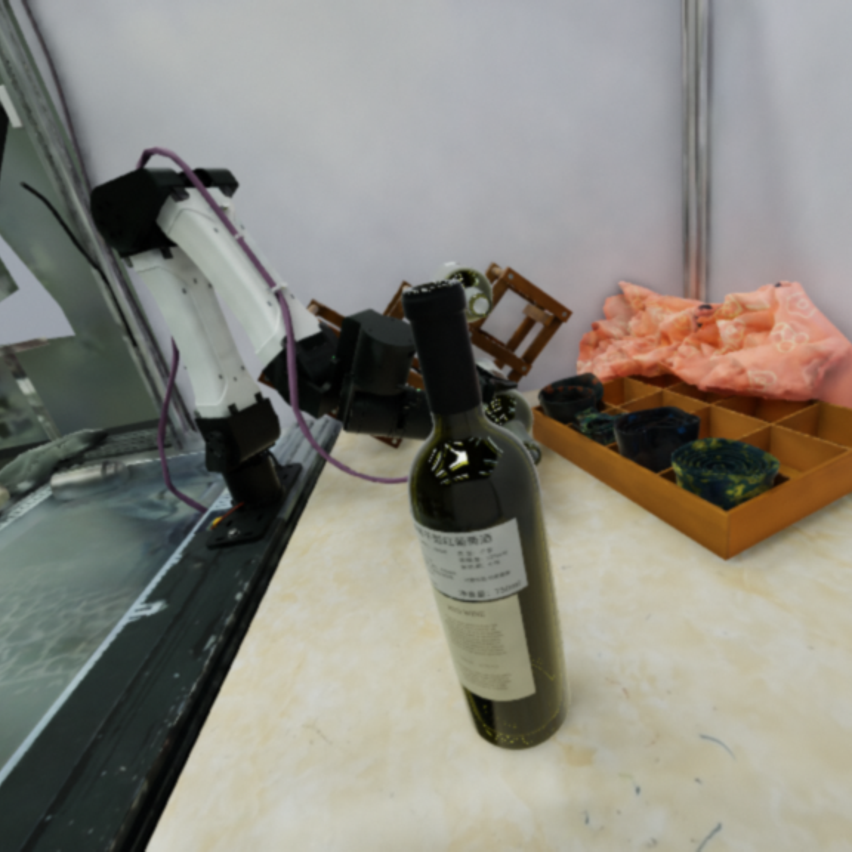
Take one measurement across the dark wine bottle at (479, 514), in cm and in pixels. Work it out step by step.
True size: about 7.0 cm
Endpoints: (414, 525), (542, 505)
Size in the image = sqrt((542 - 414)^2 + (525 - 505)^2) = 130 px
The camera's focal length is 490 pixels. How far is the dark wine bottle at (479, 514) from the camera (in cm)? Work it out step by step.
Distance from the camera = focal length * true size / size in the image = 490 * 7.0 / 130 = 26.4 cm
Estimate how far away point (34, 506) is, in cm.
82.9
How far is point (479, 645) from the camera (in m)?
0.277
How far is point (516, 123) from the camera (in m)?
0.806
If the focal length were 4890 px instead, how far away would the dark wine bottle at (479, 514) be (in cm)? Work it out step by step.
Distance from the camera = focal length * true size / size in the image = 4890 * 7.0 / 130 = 263.3 cm
